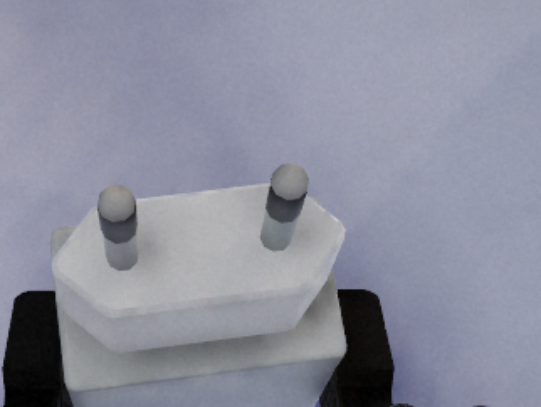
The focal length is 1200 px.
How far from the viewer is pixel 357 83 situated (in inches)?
9.16

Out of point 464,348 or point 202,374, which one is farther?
point 464,348

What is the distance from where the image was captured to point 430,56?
0.236 metres

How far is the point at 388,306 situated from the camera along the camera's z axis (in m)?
0.217

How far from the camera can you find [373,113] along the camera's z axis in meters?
0.231

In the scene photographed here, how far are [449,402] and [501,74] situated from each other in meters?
0.065

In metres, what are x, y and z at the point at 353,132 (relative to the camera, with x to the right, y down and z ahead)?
(0.016, -0.013, 0.229)

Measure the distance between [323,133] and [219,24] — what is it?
0.030m

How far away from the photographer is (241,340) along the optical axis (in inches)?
6.11

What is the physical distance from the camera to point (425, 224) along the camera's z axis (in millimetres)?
224

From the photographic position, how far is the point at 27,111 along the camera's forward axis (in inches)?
8.89

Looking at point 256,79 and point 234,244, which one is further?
point 256,79

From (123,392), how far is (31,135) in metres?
0.082

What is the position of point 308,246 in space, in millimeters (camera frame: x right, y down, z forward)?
(4, 5, 142)

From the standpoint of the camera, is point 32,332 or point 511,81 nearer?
point 32,332

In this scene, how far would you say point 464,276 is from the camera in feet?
0.723

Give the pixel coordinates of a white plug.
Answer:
(210, 335)

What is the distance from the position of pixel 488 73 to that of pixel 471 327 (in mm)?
51
